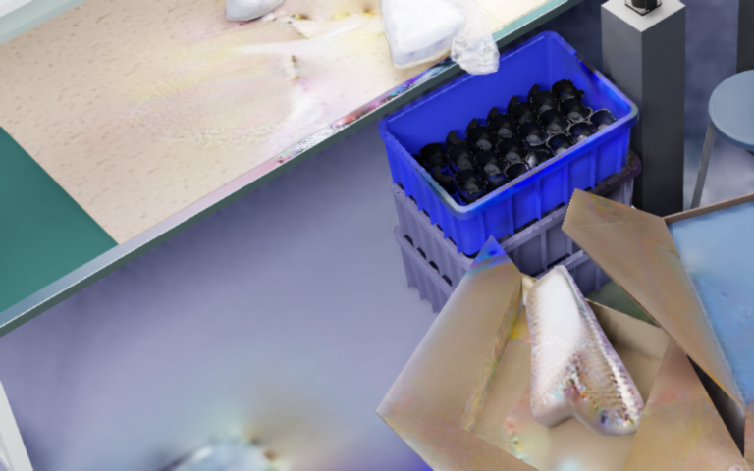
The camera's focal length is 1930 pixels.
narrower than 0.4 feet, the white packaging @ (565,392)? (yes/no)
No
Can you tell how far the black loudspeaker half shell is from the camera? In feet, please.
Approximately 15.4 feet
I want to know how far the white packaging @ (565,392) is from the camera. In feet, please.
Approximately 13.6 feet
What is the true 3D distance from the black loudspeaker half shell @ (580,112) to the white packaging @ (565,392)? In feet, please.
Approximately 2.8 feet
